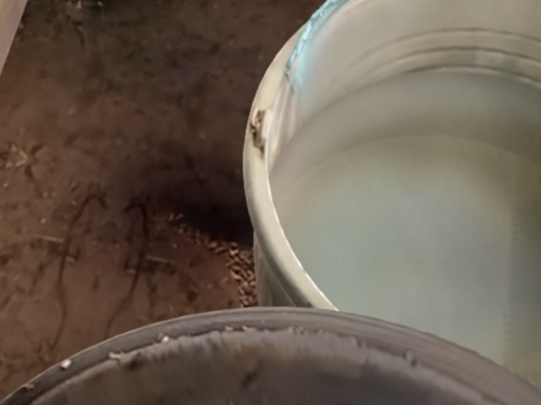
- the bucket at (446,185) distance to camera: 76.1 centimeters
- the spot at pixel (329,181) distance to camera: 75.4 centimeters
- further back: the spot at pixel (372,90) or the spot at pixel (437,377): the spot at pixel (372,90)
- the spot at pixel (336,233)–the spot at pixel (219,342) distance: 23.1 centimeters
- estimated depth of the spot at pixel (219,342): 51.7 centimeters
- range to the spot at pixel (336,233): 73.2 centimeters
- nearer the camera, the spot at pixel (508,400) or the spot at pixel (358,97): the spot at pixel (508,400)
